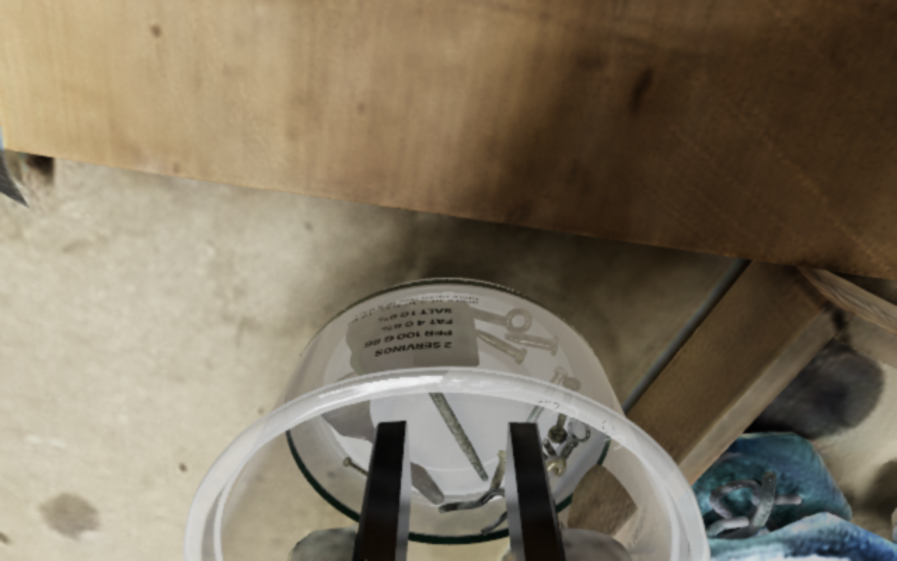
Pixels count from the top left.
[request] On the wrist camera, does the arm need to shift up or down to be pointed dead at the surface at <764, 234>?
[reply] up
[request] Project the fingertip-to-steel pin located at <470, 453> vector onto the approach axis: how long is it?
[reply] 4.7 cm
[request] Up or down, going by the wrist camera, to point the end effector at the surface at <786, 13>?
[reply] up
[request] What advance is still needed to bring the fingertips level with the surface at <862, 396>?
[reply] 4.1 cm
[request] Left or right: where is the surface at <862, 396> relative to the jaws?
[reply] right
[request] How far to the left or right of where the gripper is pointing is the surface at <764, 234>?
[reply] right 7.3 cm
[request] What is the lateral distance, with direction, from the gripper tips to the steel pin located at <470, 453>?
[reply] right 0.5 cm
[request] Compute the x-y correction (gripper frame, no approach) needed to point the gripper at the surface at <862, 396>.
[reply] right 11.8 cm; down 1.7 cm
